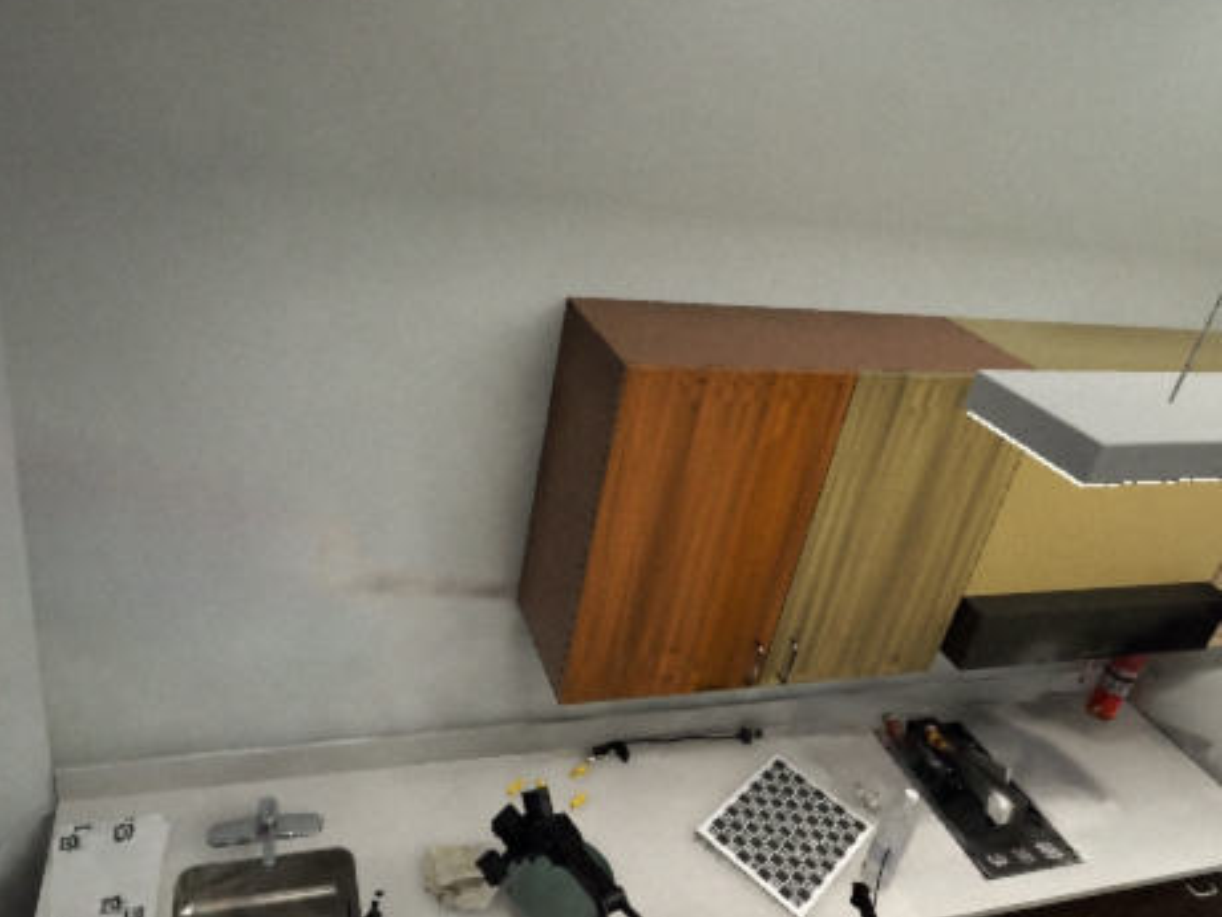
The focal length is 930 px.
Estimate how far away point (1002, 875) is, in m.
2.311
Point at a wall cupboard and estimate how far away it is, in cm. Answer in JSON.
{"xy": [548, 556], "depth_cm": 198.0}
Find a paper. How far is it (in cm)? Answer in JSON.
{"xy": [88, 891], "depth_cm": 192.4}
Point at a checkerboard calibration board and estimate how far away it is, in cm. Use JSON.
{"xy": [798, 819], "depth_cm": 235.8}
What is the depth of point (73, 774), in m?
2.075
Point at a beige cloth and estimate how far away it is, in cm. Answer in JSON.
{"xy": [452, 886], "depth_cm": 204.2}
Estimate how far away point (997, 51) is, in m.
1.886
